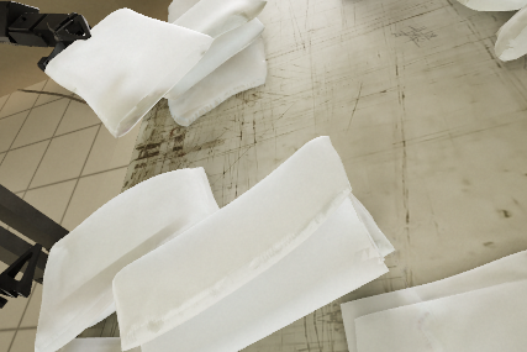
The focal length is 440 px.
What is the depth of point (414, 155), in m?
0.81
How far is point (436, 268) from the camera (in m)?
0.67
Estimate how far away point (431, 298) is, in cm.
62.2
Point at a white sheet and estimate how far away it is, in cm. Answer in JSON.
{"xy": [242, 63], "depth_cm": 120.8}
